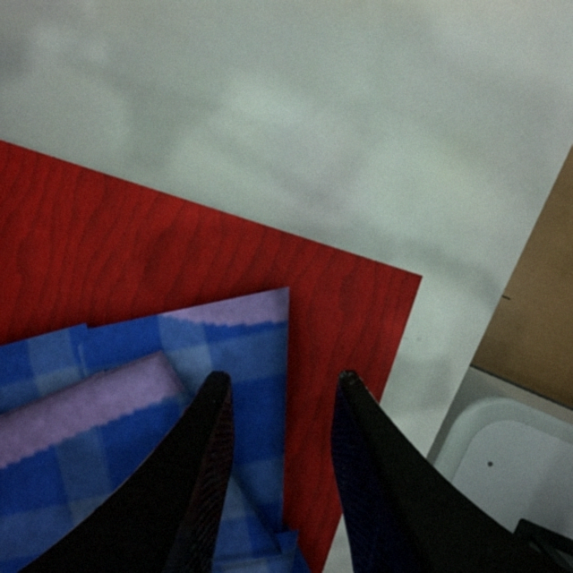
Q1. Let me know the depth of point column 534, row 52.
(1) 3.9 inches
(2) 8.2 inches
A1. 2

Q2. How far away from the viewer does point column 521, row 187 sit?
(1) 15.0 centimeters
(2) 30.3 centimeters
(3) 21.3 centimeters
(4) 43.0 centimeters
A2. 3

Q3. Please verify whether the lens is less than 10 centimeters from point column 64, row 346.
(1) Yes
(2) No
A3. 2

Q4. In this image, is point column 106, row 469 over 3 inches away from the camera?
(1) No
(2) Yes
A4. 2

